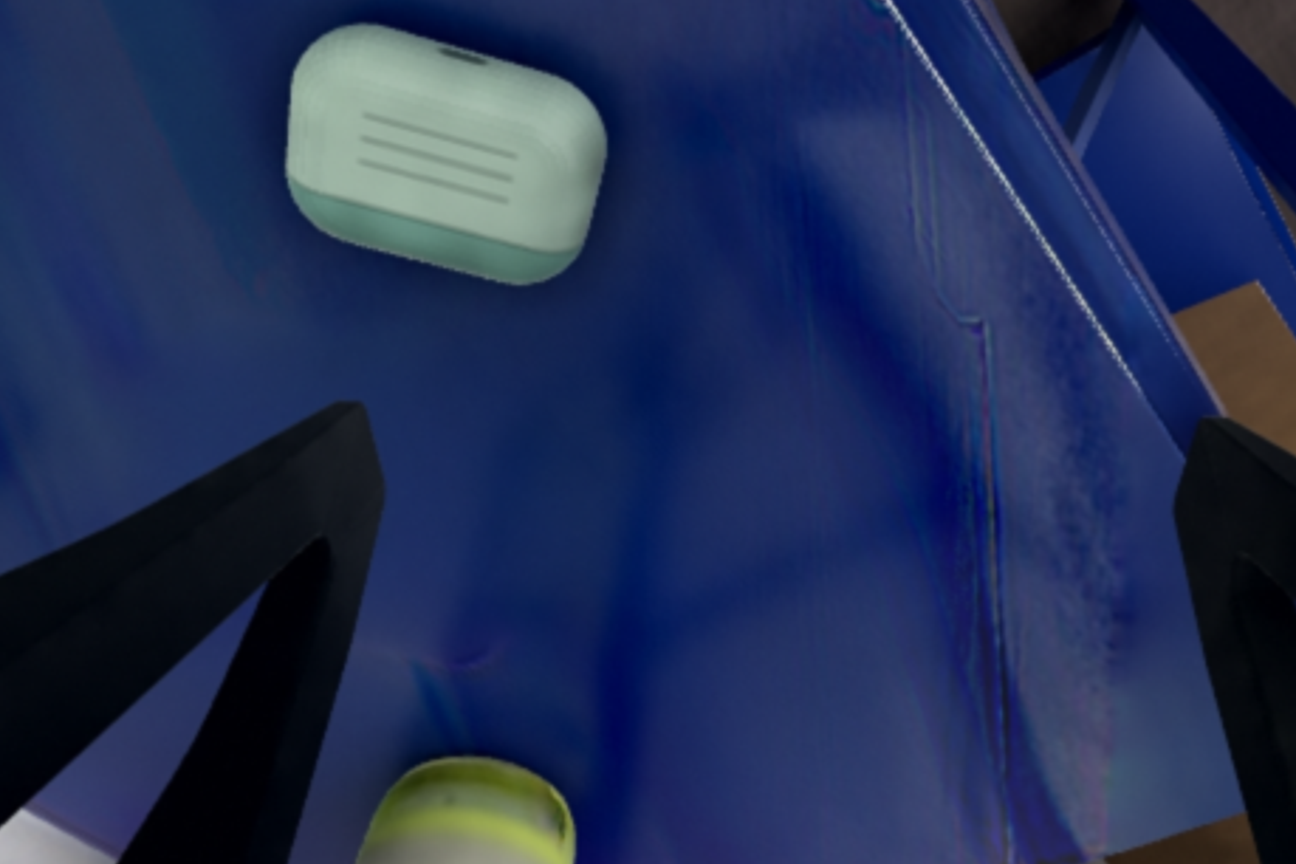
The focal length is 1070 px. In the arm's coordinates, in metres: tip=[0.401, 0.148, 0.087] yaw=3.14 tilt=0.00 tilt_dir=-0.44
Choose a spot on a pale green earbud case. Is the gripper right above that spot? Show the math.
Pale green earbud case: pixel (410, 190)
Spot straight below the gripper: (781, 68)
Error right in the picture ≈ -0.072 m
Error up in the picture ≈ -0.017 m
Picture right, in the arm's axes = (cos(yaw), sin(yaw)) = (cos(3.14), sin(3.14)) = (-1.000, 0.002)
Picture up, in the arm's axes = (-sin(yaw), cos(yaw)) = (-0.002, -1.000)
Move = error right × picture right + error up × picture up = -0.072 × (-1.000, 0.002) + (-0.017) × (-0.002, -1.000) = (0.072, 0.017) m
Goal = tip + move = (0.401, 0.148) + (0.072, 0.017) = (0.473, 0.165) m
Length of the move = √(0.072² + 0.017²) = 0.074 m
Lined up (within 0.02 m)? 0.074 ≥ 0.02, so no
